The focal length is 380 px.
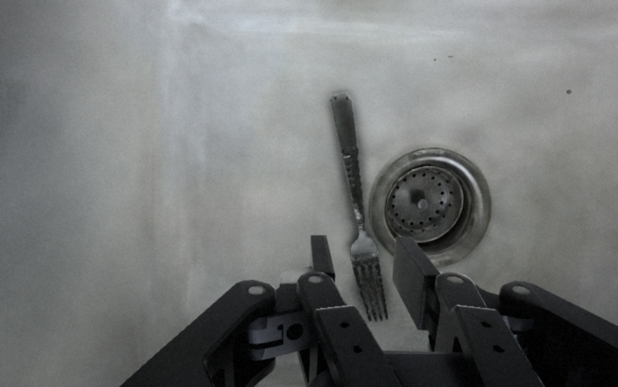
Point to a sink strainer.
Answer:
[430, 206]

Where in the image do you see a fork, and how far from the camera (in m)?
(346, 120), 0.340 m

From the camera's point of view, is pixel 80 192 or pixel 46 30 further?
pixel 80 192

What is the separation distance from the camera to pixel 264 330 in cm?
11.2

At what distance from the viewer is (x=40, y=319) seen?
0.210 metres

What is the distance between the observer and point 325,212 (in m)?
0.350

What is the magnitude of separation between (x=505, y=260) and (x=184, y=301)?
29.9 centimetres

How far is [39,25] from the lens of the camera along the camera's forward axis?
19.9 centimetres

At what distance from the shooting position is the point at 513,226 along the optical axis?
0.356m

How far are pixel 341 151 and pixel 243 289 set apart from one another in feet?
0.790

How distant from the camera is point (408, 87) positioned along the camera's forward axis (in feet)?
1.135

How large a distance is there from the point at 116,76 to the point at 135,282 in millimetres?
156

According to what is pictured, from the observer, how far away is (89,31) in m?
0.238

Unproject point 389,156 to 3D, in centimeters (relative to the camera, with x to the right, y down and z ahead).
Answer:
(7.5, -3.4, 35.3)

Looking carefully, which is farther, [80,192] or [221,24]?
[221,24]

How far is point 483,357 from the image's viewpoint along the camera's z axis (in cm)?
8.2

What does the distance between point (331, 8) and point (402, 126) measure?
0.392ft

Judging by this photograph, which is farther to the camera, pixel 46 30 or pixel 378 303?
pixel 378 303

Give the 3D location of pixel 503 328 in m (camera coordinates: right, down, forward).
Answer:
(0.047, 0.033, 0.092)
